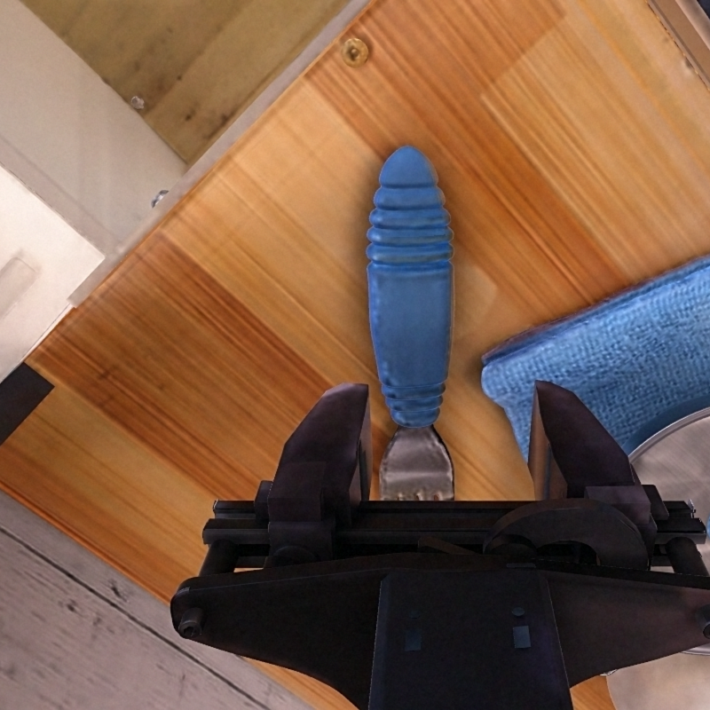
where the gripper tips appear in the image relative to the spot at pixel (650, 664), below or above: above
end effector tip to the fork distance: 4 cm
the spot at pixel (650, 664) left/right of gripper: right
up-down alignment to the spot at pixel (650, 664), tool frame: 12 cm down
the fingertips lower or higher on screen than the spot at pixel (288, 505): higher
